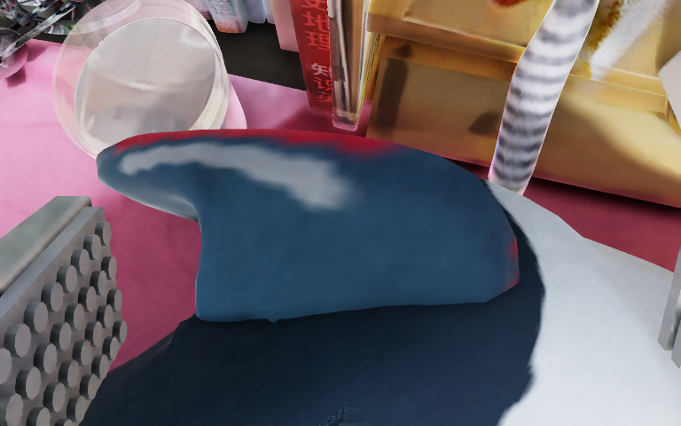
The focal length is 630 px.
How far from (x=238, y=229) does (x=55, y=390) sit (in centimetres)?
4.8

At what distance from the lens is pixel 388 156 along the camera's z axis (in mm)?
105

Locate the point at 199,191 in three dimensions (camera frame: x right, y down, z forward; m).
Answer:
(-0.027, -0.004, 0.121)

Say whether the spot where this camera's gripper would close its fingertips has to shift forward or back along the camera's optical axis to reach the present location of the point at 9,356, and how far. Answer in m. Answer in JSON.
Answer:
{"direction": "back", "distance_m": 0.040}

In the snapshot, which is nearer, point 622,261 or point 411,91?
point 622,261

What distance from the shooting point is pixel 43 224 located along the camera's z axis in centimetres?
7.6

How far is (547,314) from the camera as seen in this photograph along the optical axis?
0.392 feet

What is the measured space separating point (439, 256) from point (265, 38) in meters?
0.201

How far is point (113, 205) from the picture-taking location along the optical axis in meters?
0.251

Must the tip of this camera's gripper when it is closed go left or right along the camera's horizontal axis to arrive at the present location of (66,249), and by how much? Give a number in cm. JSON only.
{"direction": "left", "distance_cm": 4.0}

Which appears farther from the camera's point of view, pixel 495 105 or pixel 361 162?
pixel 495 105

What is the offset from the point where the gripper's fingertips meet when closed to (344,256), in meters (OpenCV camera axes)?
(-0.007, 0.003, 0.006)

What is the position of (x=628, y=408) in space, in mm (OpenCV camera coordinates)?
(56, 38, 123)

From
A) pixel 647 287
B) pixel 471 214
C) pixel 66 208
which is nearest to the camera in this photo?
pixel 66 208

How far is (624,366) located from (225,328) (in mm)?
78

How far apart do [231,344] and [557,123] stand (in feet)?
0.446

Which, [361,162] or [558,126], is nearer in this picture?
[361,162]

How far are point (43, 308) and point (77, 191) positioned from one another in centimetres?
20.3

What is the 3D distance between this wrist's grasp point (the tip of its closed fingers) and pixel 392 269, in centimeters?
0.9

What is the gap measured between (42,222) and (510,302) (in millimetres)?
80

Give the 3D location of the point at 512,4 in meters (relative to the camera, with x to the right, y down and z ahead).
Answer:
(0.048, -0.058, 0.174)

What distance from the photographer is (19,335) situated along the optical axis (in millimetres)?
60

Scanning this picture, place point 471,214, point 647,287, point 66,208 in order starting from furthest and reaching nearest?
point 647,287 → point 471,214 → point 66,208

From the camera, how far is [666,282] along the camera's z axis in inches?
6.63

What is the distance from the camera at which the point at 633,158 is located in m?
0.211

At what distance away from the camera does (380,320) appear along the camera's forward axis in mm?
108

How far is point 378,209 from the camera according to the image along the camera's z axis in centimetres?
10.2
